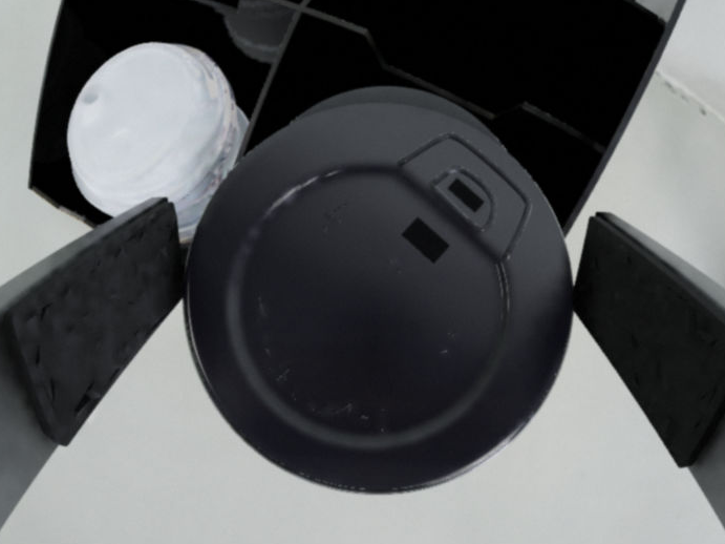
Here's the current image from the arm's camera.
### The stacked white lid at (173,125): left or right of the hand?
A. right B. left
B. left

### Tool tip moves 5 cm along its heading. Still short of the stacked white lid at (173,125) afterwards?
A. No B. Yes
B. Yes

### How should the TCP move vertically in its camera image, up or down, to point straight at the stacked white lid at (173,125)?
A. down B. up
B. up

